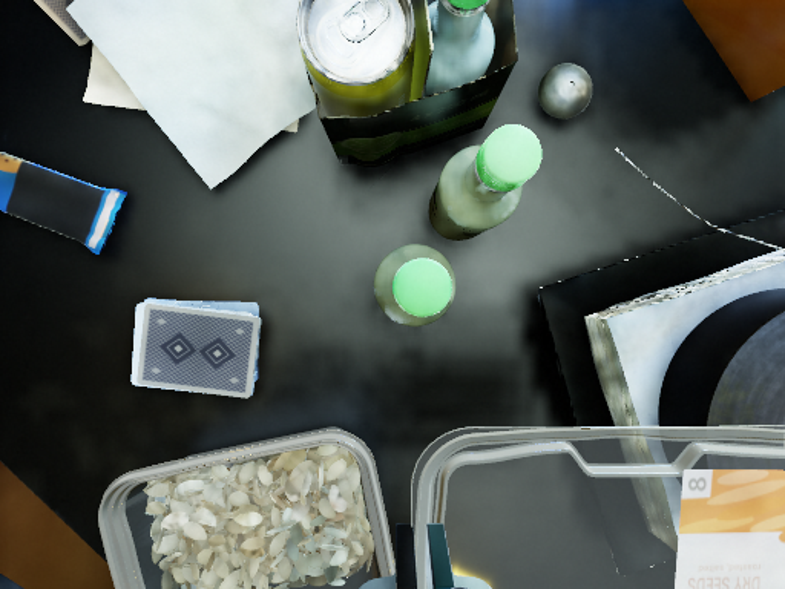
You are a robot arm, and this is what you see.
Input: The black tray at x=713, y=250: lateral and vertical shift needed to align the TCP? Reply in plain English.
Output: It needs 22 cm to the right and 12 cm up.
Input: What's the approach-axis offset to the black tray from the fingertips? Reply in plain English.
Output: Approximately 16 cm.
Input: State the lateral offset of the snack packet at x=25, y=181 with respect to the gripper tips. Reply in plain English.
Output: That's 29 cm to the left.
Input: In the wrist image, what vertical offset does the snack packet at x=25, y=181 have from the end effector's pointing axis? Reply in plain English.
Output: Shift 17 cm up to line up.
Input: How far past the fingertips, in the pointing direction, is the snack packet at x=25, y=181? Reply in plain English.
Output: Close to 18 cm.
